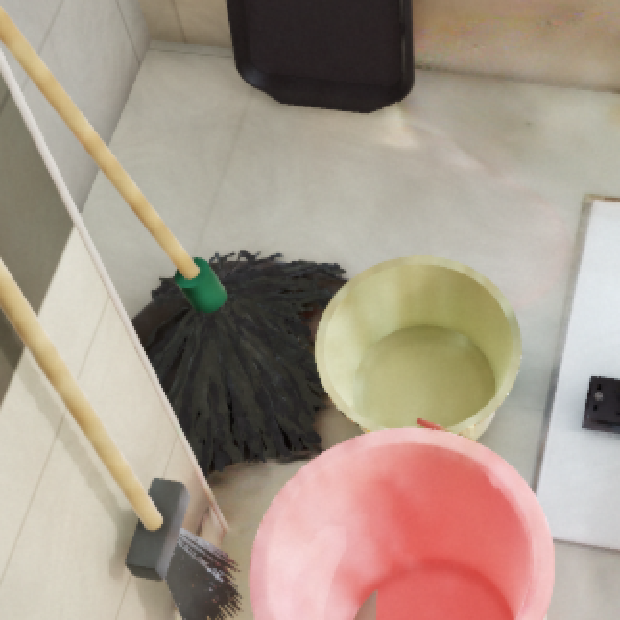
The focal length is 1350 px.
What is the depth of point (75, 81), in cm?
210.2
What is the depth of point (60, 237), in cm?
124.5
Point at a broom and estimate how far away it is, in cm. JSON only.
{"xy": [160, 509], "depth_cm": 149.0}
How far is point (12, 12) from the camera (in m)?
1.88
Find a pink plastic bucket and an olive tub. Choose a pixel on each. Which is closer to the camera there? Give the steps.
Pink plastic bucket: at (463, 528), depth ≈ 173.0 cm
Olive tub: at (402, 352), depth ≈ 199.8 cm
Comparison: 173.0 < 199.8
Closer to the camera: pink plastic bucket
